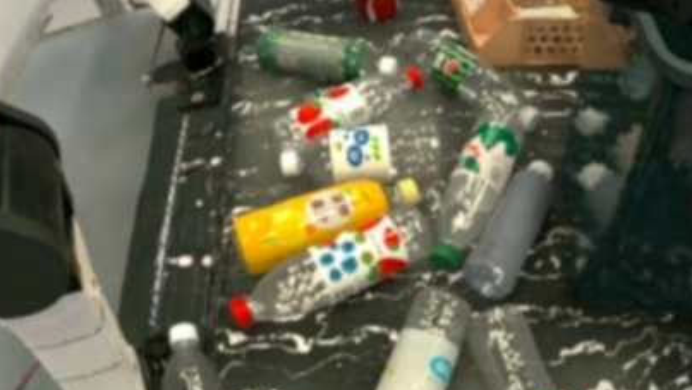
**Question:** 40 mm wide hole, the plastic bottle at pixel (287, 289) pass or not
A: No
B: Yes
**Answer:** A

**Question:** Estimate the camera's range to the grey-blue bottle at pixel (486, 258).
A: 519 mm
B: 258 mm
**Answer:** A

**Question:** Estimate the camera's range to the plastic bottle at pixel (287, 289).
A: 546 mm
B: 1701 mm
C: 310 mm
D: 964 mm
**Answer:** A

